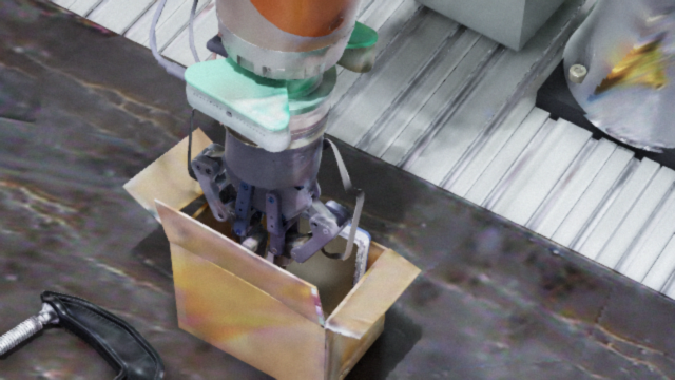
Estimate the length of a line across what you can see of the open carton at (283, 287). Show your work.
Actual span ≈ 22.4 cm
Opposite edges: (147, 212), (376, 338)
Span in pixels = √((376 - 147)² + (338 - 212)²) = 261 px
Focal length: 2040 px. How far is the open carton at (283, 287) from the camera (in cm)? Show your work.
Depth = focal length · actual span / span in pixels = 2040 · 22.4 / 261 = 175.1 cm
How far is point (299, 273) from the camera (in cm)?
171.7
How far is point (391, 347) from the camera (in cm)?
174.7
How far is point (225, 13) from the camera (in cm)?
144.7
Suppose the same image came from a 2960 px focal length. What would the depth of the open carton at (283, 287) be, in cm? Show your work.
Depth = focal length · actual span / span in pixels = 2960 · 22.4 / 261 = 254.0 cm
